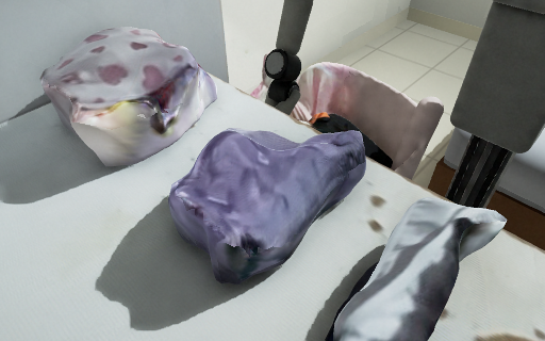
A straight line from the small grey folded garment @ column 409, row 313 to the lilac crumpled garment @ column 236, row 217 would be 3.9 inches long.
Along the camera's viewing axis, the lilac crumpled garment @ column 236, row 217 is 8.5 inches out.
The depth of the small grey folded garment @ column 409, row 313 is 6.0 inches.
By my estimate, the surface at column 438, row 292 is 6.2 inches from the camera.
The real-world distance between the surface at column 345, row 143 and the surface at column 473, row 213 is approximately 3.5 inches.
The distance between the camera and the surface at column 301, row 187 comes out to 9.3 inches.
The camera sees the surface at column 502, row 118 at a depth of 31.1 inches.
